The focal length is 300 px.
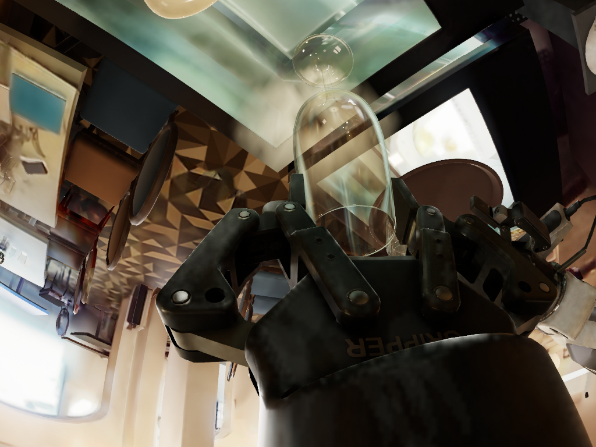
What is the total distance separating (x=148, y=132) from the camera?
1.340 meters

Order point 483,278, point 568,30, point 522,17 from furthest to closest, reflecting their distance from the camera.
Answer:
1. point 522,17
2. point 568,30
3. point 483,278

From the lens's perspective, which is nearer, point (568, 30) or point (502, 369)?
point (502, 369)

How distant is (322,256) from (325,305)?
0.60 inches

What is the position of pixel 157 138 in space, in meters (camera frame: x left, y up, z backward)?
(0.696, 0.422, -1.331)

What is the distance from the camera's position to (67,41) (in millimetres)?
1039

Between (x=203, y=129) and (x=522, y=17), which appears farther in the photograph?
(x=203, y=129)

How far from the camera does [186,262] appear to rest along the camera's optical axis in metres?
0.091

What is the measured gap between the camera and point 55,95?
0.799 metres

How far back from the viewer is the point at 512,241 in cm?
27.8

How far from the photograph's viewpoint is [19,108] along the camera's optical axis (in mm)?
795

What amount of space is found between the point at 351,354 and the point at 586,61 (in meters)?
0.692

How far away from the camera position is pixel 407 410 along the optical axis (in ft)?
0.110

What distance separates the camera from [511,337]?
0.041 m

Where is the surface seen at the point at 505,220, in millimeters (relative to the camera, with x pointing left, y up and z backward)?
(-211, 3, -254)

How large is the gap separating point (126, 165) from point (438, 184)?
162.2 cm

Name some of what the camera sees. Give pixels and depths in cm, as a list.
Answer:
- champagne flute (348, 160): 14.3 cm

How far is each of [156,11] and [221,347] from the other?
1.446 feet
